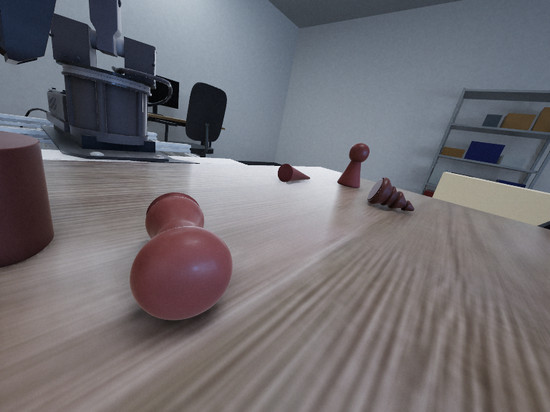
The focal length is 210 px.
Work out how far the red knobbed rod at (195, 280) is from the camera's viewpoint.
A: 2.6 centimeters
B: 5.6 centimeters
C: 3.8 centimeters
B
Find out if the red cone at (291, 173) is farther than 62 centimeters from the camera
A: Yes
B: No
B
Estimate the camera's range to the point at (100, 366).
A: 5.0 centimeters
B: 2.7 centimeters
A
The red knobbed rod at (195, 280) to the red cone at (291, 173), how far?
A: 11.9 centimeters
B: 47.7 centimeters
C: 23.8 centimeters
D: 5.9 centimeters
C
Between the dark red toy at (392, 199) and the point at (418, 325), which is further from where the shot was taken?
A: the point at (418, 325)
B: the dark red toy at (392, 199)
B
